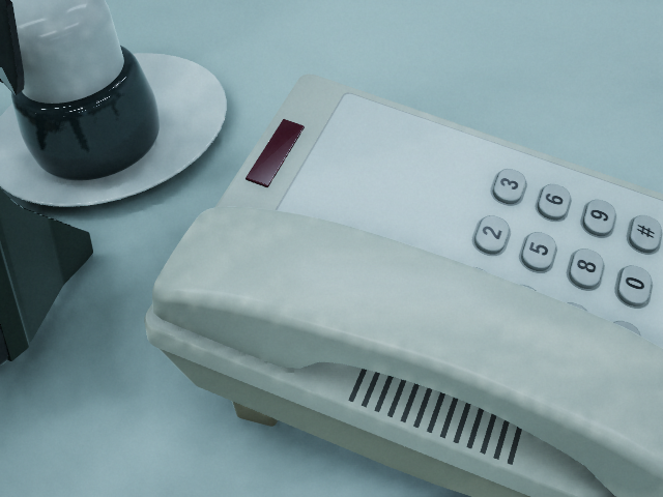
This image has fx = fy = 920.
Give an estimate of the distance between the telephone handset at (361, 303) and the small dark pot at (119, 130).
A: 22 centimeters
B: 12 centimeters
A
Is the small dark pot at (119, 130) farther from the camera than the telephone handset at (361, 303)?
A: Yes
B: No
A
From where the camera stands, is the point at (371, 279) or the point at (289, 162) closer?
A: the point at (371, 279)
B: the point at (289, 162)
A
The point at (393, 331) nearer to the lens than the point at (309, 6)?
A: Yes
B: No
A
